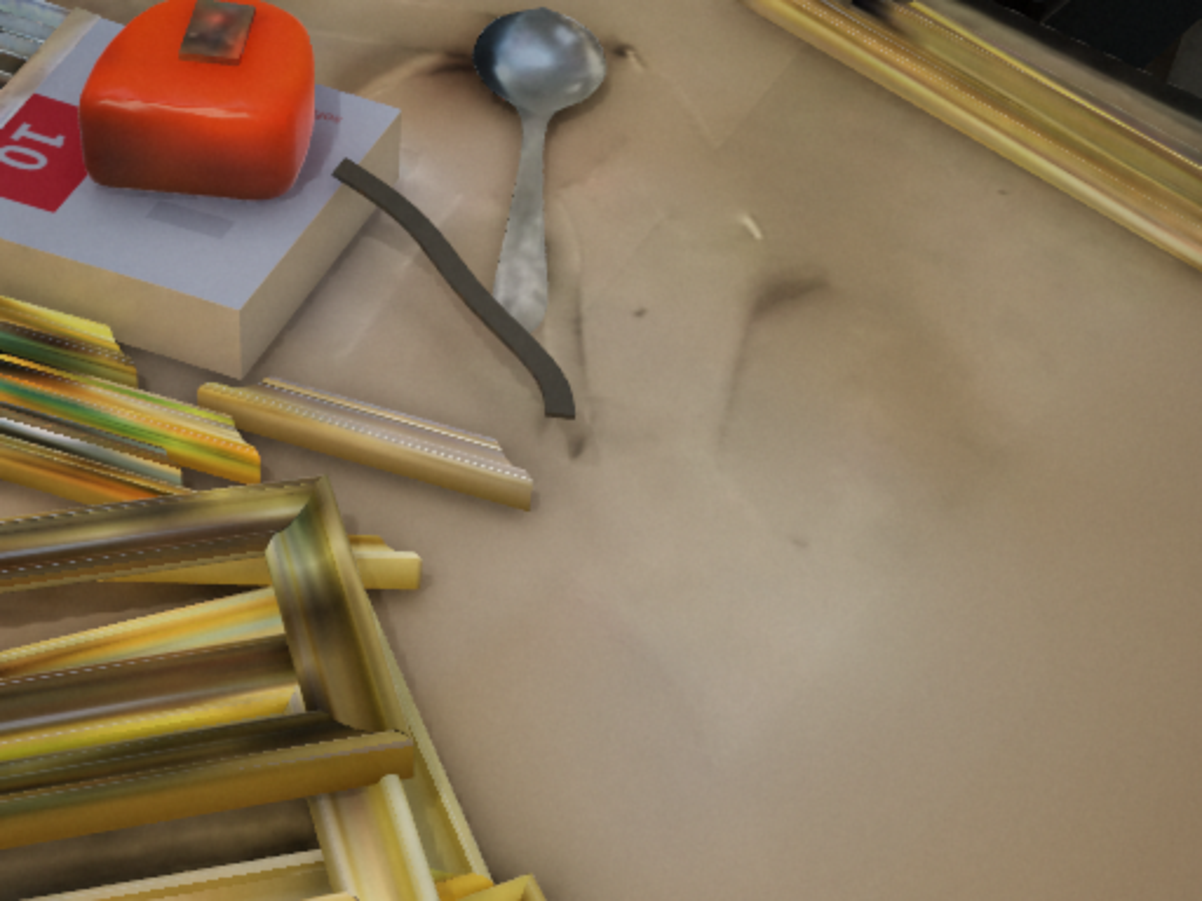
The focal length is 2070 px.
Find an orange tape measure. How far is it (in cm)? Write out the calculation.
Position in the image: (221, 76)
Opposite edges: (79, 100), (313, 100)
Apparent size = 313 - 79 = 234 px
Actual size ≈ 7.5 cm
Depth = focal length · actual size / apparent size = 2070 · 7.5 / 234 = 66.3 cm
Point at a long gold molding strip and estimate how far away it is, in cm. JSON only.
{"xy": [897, 71], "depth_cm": 81.2}
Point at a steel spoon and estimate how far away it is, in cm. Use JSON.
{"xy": [536, 62], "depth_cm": 80.4}
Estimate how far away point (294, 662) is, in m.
0.552
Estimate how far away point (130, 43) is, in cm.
67.7
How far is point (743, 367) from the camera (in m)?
0.698
